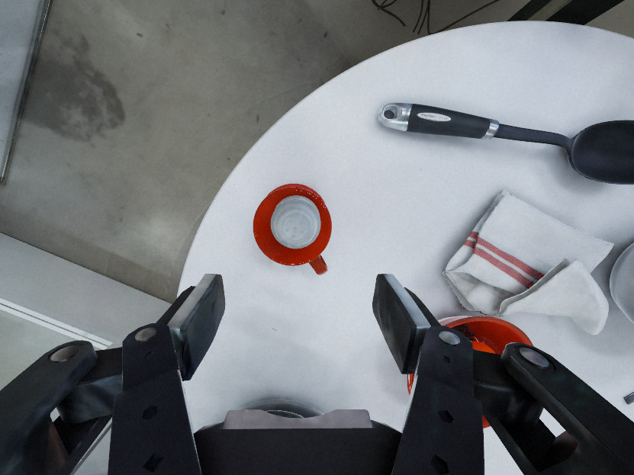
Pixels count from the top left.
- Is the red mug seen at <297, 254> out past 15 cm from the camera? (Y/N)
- Y.
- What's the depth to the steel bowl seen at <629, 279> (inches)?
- About 13.0 in.
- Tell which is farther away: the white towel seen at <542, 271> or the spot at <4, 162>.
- The spot at <4, 162>.
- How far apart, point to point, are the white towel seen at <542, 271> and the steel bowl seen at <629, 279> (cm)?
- About 11.0 cm.
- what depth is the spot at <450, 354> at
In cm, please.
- About 6.7 cm.
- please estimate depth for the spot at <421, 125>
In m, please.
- About 0.293 m.
